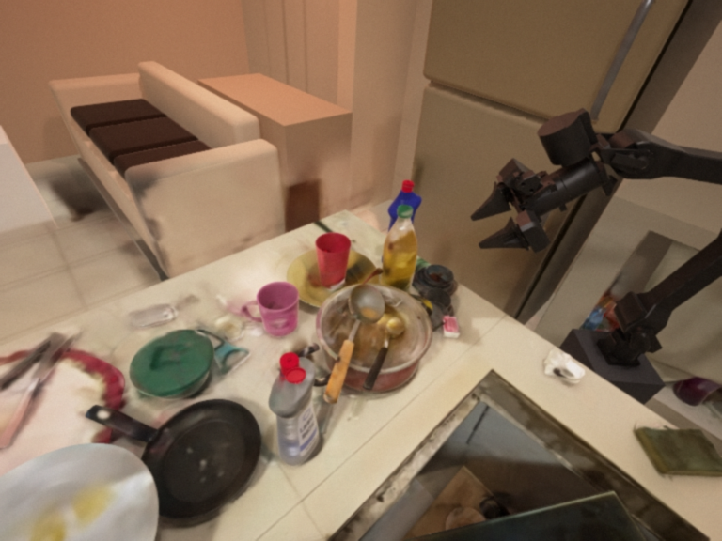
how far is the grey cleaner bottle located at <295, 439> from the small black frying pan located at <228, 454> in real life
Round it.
Somewhere around 6in.
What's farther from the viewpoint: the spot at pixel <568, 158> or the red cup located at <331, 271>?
That would be the red cup located at <331, 271>.
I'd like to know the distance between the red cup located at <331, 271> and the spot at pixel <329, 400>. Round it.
I get 14in.
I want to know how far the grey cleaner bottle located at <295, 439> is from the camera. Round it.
Approximately 20in.
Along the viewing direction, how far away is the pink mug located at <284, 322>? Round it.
Roughly 29in from the viewpoint.
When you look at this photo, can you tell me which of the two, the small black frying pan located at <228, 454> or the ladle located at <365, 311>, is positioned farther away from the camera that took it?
the ladle
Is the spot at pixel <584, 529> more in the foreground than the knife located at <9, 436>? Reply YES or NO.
YES
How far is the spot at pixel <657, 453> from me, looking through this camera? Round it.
About 24in from the camera.
